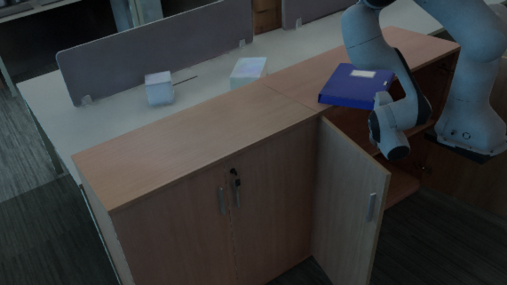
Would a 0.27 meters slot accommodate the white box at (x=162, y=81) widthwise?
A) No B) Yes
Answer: B) Yes
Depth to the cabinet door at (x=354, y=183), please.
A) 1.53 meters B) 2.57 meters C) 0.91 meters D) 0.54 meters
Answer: A) 1.53 meters
